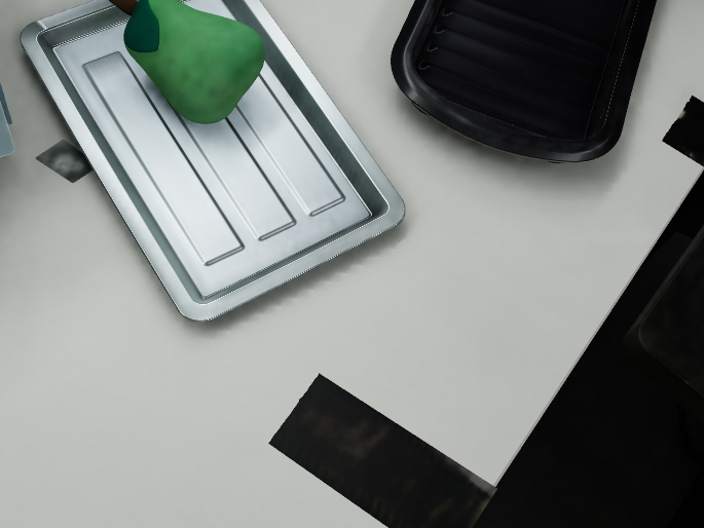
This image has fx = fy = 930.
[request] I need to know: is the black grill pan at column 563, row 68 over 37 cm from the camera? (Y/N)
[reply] Y
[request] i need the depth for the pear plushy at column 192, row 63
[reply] 52.8 cm
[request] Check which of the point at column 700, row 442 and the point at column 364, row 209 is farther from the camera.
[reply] the point at column 700, row 442
